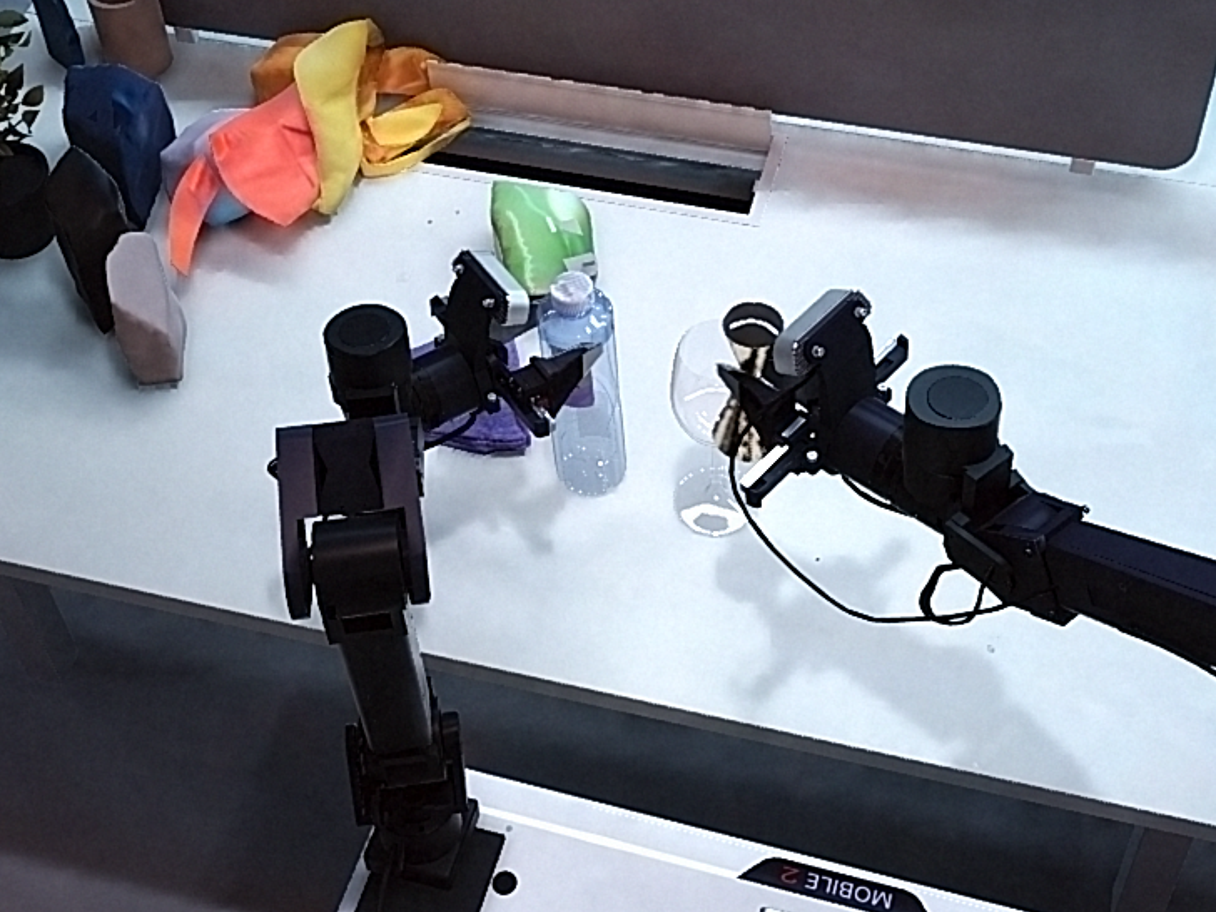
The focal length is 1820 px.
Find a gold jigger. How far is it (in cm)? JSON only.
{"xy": [764, 323], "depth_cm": 127.0}
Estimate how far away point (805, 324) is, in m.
1.187
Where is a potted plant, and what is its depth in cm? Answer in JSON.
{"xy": [0, 196], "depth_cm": 178.1}
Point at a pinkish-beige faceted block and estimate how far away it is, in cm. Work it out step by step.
Position in the image: (162, 329)
Endpoints: (132, 232), (162, 384)
Apparent size = √((162 − 132)² + (384 − 232)²) = 155 px
Real size ≈ 14.3 cm
Distance from the camera = focal length × real size / apparent size = 1820 × 14.3 / 155 = 167.9 cm
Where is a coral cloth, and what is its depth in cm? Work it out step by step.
Position in the image: (269, 139)
Endpoints: (170, 208), (313, 137)
Apparent size = √((313 − 170)² + (208 − 137)²) = 160 px
Real size ≈ 16.1 cm
Distance from the camera = focal length × real size / apparent size = 1820 × 16.1 / 160 = 183.1 cm
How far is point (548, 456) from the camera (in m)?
1.618
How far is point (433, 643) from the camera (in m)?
1.489
